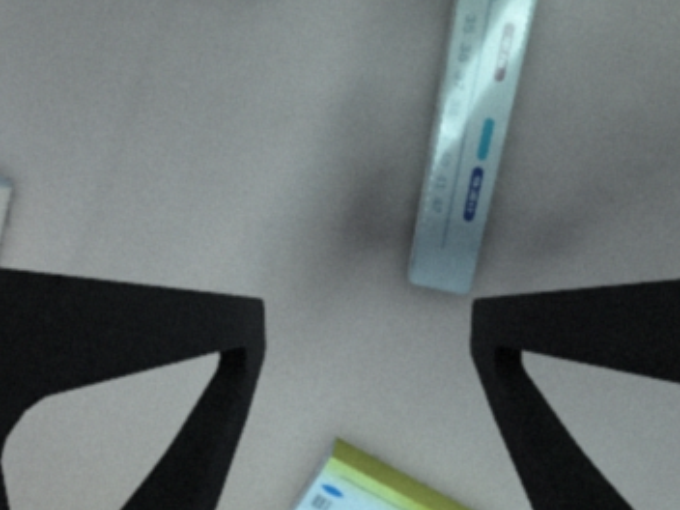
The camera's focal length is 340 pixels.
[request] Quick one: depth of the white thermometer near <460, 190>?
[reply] Roughly 14.5 cm.
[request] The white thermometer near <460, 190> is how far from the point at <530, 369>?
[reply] Roughly 10.4 cm.
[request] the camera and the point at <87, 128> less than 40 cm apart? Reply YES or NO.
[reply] YES.
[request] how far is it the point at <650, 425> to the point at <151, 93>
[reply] Roughly 30.4 cm.
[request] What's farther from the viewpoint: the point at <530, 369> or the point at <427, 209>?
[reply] The point at <530, 369>.
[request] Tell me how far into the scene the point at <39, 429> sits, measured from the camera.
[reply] Roughly 25.1 cm.
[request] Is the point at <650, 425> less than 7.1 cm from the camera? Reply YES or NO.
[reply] NO.
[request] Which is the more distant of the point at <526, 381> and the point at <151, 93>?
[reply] The point at <151, 93>.
